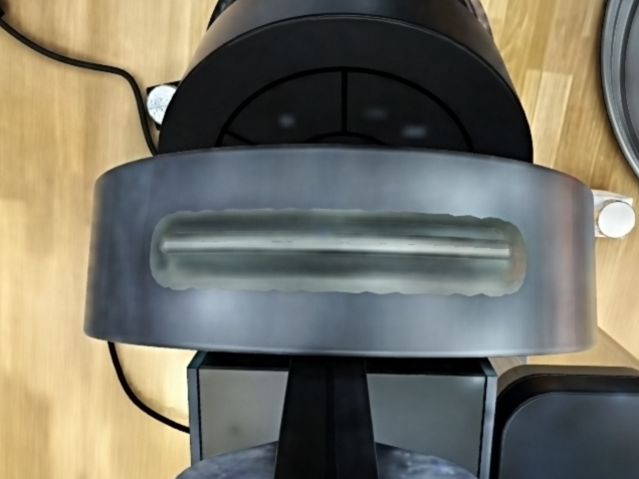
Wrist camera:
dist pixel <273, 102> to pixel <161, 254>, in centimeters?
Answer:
6.5 centimeters or so.
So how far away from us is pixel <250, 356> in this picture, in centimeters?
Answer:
Pixel <250, 356> sits about 23.5 centimeters away.
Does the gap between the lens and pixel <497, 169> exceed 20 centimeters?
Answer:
Nope.
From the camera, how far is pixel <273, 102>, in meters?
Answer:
Estimated at 0.142 meters.
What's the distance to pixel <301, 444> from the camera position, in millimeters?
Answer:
Approximately 64 millimeters.
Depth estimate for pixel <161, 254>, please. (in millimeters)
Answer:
Pixel <161, 254> sits about 91 millimeters away.
